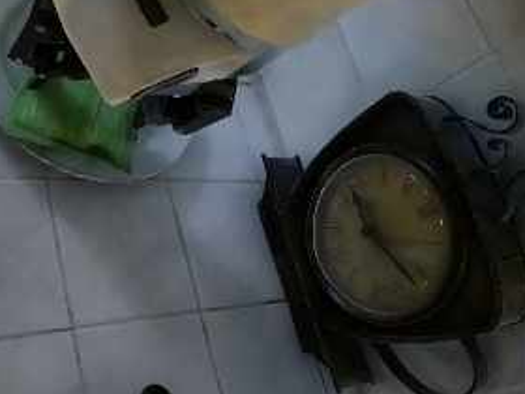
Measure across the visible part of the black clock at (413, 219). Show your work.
Actual size ≈ 20.8 cm
Endpoints: (361, 112), (488, 374)
Apparent size = √((488 - 361)² + (374 - 112)²) = 291 px
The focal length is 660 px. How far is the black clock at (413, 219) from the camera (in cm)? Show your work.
Depth = focal length · actual size / apparent size = 660 · 20.8 / 291 = 47.2 cm
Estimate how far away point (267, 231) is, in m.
0.591
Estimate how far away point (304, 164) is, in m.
0.633
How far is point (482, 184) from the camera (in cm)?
46.1
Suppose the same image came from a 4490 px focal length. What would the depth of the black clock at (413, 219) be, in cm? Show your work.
Depth = focal length · actual size / apparent size = 4490 · 20.8 / 291 = 320.9 cm
